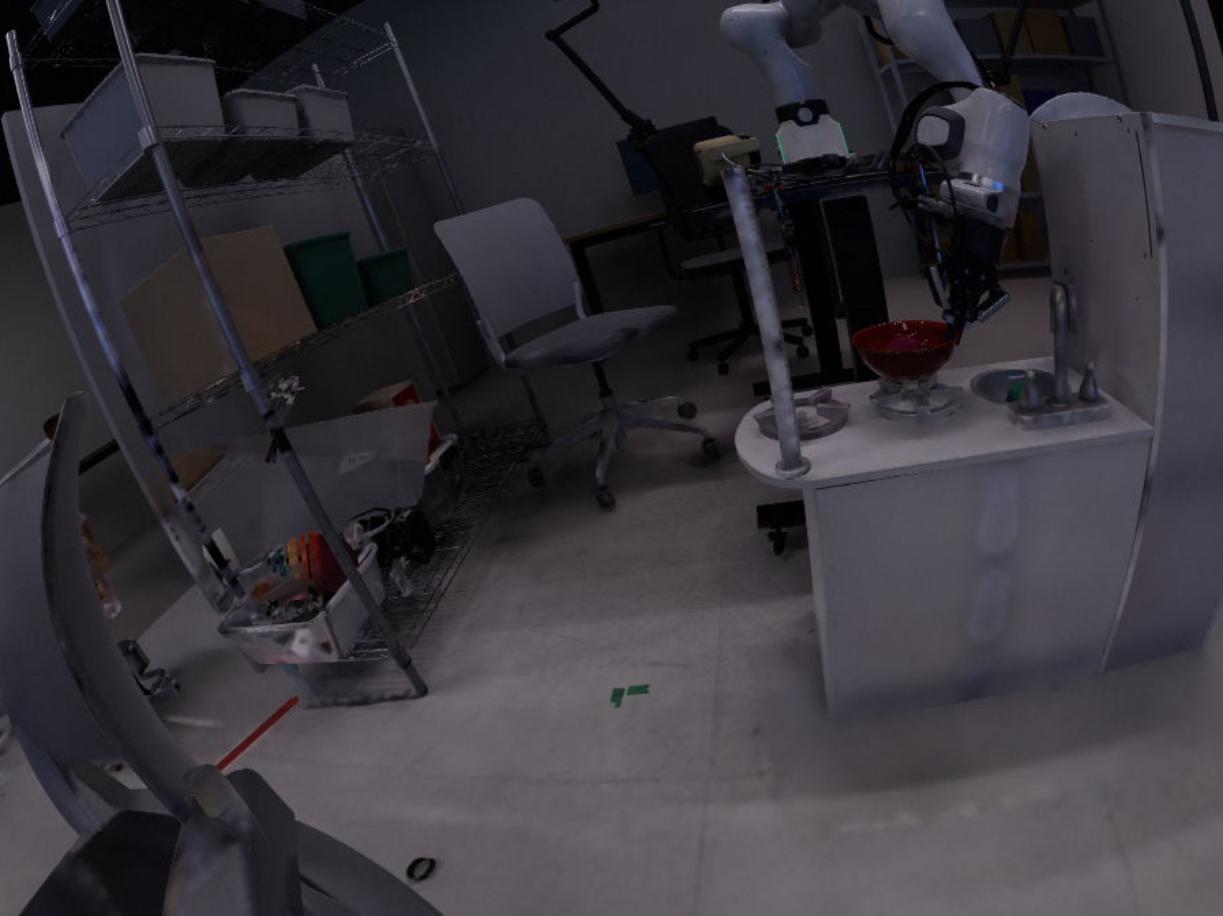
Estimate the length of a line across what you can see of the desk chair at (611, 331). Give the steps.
Actual size ≈ 56.3 cm
Endpoints: (507, 371), (674, 307)
Size in pixels = sqrt((674 - 507)^2 + (371 - 307)^2) = 179 px
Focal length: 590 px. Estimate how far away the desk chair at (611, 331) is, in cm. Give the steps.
Depth = focal length * actual size / size in pixels = 590 * 56.3 / 179 = 185.6 cm
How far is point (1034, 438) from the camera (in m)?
0.531
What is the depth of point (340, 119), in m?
1.321
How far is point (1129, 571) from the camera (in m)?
0.539
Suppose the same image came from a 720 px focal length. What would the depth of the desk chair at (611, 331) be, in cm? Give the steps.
Depth = focal length * actual size / size in pixels = 720 * 56.3 / 179 = 226.5 cm
